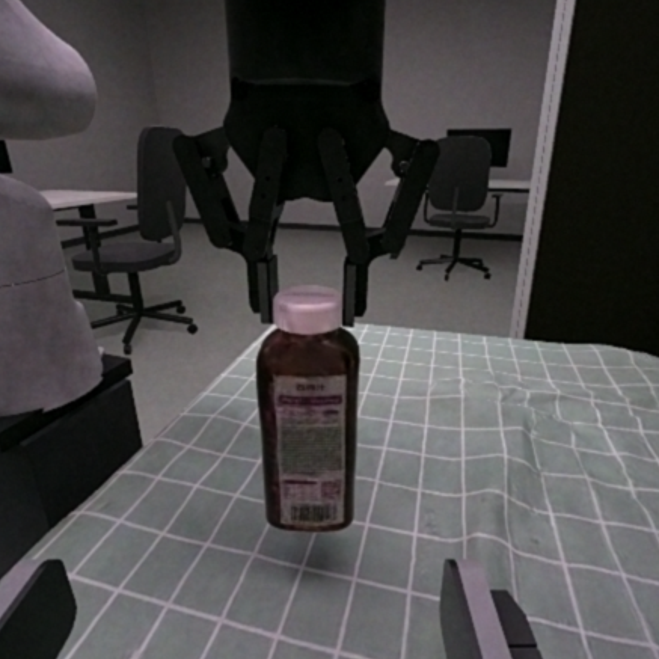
How far away from the viewer does the dark brown bottle near x=312, y=487 sit?
[1] 163mm
[2] 62mm
[3] 100mm
[4] 264mm
4
How far away from the viewer does the surface at x=362, y=47 sit?
[1] 181mm
[2] 113mm
[3] 463mm
[4] 289mm
1
How far away from the viewer does the surface at x=359, y=569 sit?
[1] 302mm
[2] 182mm
[3] 110mm
1
